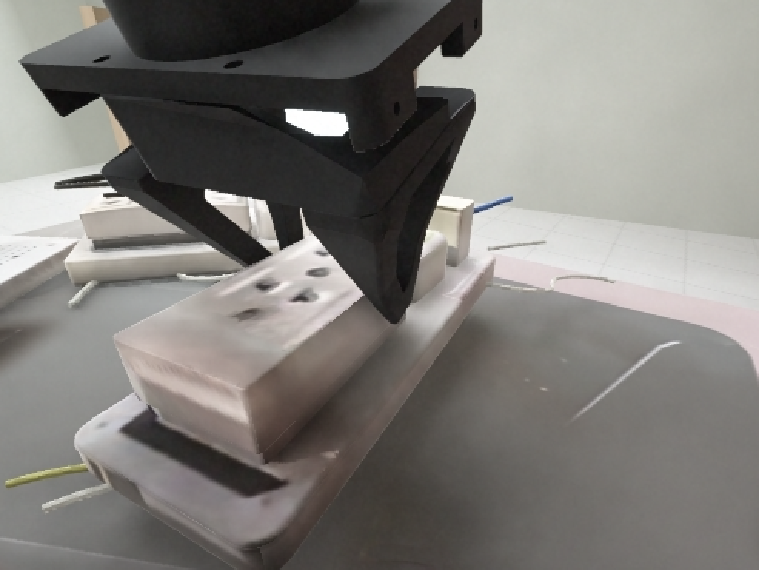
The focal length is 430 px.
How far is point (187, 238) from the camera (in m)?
0.306
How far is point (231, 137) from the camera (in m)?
0.095
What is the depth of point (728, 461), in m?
0.181
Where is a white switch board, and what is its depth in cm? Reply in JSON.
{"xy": [244, 390], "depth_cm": 10.2}
